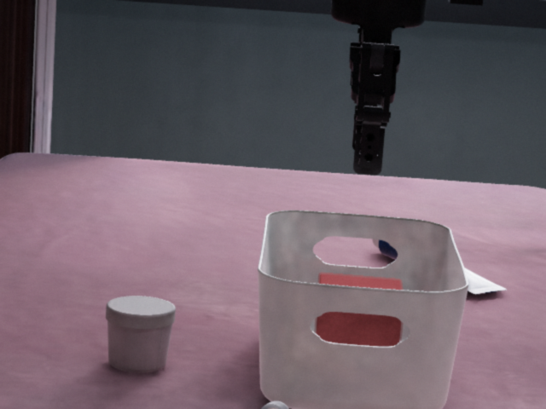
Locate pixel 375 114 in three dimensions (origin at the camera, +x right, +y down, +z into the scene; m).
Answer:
(0.078, -0.068, 1.258)

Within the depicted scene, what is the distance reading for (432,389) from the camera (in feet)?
4.16

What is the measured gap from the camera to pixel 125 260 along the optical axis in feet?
5.50

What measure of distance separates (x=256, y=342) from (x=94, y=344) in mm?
142

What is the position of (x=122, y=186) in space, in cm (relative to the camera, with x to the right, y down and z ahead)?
(-18.2, -2.2, 200.8)

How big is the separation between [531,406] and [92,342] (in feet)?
1.22

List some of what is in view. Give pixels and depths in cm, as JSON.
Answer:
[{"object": "white round jar", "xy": [134, 342], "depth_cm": 133.1}, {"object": "white basket", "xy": [376, 373], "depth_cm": 125.9}]

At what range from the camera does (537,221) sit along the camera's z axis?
1978 millimetres

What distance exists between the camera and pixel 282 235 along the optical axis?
1467 millimetres

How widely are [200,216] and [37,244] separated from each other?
23.9cm

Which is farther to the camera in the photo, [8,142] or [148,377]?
[8,142]

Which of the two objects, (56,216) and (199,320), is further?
(56,216)

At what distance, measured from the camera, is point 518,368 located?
56.03 inches

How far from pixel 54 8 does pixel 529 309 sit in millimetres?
963

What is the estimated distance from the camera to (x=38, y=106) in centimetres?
231.9

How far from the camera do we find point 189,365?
4.488 feet

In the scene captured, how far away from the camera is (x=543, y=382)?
139.2cm

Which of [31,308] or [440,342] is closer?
[440,342]
